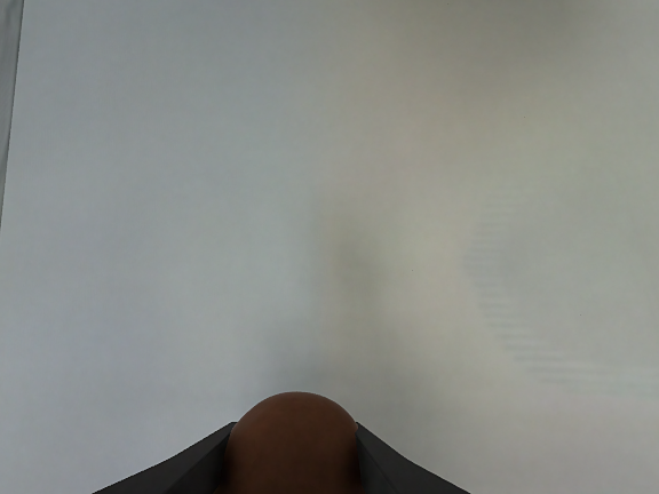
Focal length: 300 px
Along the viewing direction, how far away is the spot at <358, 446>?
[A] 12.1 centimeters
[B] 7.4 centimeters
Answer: B
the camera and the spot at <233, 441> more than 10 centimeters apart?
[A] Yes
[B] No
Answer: B
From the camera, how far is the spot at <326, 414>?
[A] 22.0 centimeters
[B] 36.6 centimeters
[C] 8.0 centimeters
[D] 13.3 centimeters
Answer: C
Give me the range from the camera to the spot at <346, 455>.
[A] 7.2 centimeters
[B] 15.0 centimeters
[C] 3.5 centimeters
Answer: A
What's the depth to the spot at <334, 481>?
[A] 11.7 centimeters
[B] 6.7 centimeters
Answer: B
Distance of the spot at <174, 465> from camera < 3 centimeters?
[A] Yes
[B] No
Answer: B
